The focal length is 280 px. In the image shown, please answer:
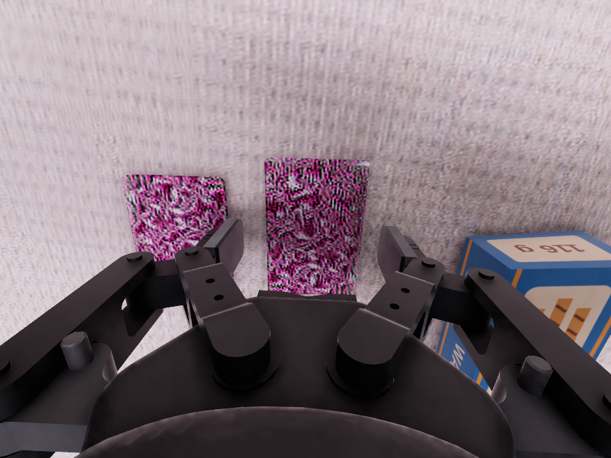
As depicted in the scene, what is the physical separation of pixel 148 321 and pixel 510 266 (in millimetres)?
158

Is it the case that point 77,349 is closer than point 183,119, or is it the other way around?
point 77,349

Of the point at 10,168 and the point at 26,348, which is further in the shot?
the point at 10,168

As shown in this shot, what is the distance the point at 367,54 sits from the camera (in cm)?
13.2

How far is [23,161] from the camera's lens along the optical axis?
0.16 metres

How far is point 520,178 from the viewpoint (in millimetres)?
153

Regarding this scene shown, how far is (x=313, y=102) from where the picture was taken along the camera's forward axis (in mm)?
141

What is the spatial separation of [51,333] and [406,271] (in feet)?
0.34

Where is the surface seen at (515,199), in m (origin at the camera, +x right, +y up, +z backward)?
(0.120, 0.017, -0.158)

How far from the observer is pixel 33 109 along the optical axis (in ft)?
0.48

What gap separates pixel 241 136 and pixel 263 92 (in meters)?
0.03

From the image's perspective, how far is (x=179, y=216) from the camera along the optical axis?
163 mm

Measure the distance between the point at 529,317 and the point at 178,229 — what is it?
6.53 inches

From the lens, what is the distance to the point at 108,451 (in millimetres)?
27

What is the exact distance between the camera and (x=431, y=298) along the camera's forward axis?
3.41 inches

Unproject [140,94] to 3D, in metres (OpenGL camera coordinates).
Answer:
(-0.084, 0.069, -0.142)

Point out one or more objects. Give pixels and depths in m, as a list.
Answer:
- pink card [312, 208]: 0.160 m

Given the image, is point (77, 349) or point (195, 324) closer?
point (77, 349)
